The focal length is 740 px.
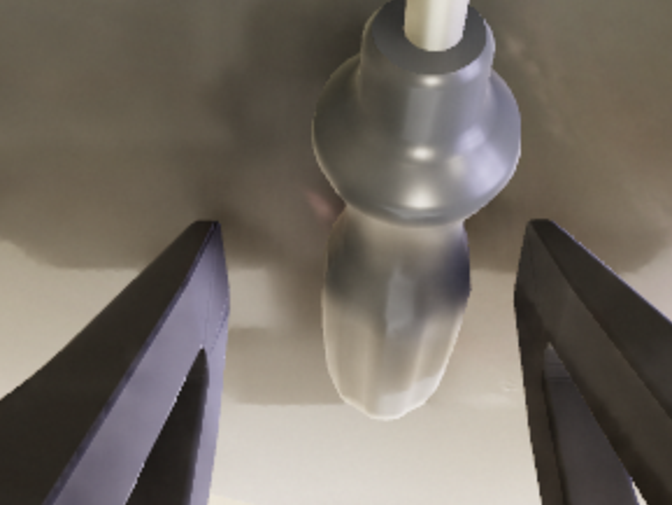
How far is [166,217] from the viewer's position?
0.09m

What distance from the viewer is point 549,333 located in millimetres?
79

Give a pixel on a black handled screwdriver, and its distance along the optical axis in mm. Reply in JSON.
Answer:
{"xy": [422, 161], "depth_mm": 54}

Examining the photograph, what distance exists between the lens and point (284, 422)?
7.29 inches

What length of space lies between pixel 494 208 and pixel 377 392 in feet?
0.09

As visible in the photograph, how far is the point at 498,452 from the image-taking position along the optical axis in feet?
0.69

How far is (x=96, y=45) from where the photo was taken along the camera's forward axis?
0.214 ft

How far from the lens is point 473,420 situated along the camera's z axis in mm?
181

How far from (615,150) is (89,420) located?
5.8 centimetres

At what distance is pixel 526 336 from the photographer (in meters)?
0.09

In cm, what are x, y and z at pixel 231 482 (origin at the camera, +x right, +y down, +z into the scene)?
(-3.4, 7.4, 25.7)

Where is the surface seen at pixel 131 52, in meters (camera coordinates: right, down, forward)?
(-0.019, -0.019, 0.066)

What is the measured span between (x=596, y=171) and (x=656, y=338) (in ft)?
0.09

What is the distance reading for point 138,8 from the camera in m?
0.06
